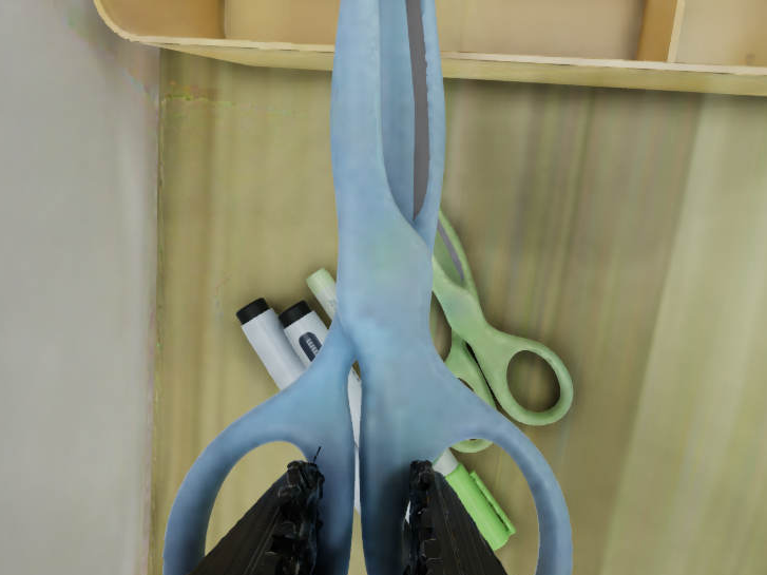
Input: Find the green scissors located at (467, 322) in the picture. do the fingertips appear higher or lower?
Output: lower
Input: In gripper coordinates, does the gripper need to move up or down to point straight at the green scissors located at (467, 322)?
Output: down
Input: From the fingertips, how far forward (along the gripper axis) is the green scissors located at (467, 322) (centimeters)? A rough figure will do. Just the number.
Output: 16
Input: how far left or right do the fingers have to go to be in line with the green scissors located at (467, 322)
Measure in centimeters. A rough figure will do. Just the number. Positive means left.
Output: -3
